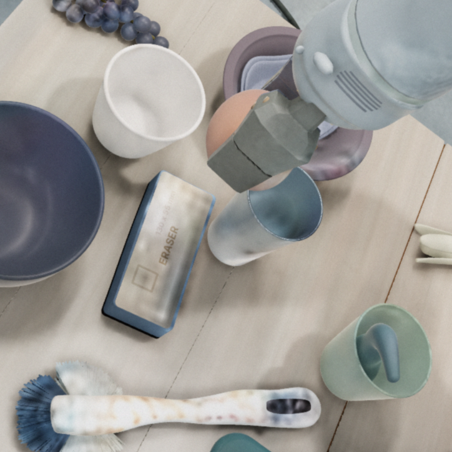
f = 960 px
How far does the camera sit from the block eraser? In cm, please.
80.5 cm
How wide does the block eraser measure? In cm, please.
6.0 cm
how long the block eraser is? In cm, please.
13.4 cm
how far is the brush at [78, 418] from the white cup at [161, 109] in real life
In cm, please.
29.2 cm
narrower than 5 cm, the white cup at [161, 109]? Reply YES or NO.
NO
